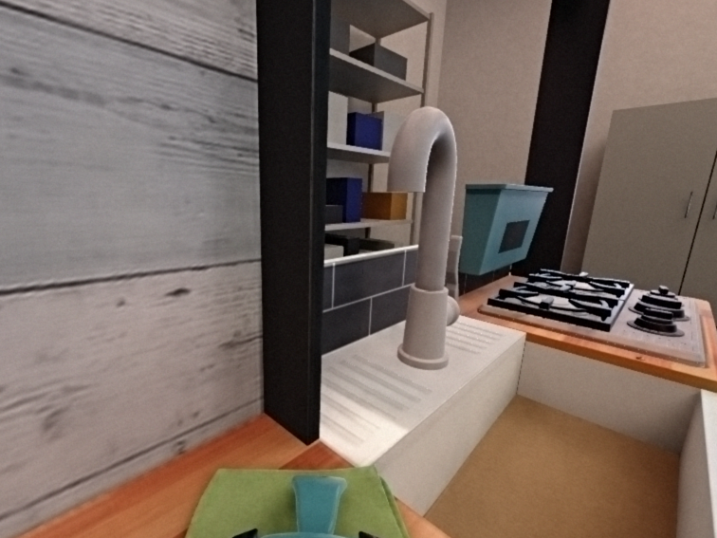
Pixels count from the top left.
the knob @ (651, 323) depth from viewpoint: 464 millimeters.
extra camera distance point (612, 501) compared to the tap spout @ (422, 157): 84 millimeters.
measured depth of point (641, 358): 412 millimeters.
